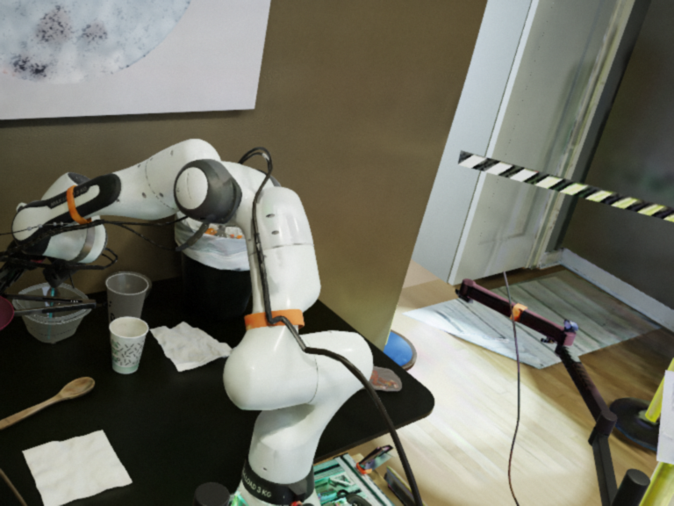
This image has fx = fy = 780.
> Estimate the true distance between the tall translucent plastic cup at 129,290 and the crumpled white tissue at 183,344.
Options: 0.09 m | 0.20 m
0.20 m
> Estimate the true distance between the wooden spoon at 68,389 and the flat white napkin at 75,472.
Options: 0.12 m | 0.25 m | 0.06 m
0.25 m
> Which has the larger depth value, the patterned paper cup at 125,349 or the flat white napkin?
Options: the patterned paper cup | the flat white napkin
the patterned paper cup
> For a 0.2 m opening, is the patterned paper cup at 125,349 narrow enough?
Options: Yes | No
Yes
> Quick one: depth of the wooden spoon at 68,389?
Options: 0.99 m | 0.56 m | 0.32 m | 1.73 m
1.73 m
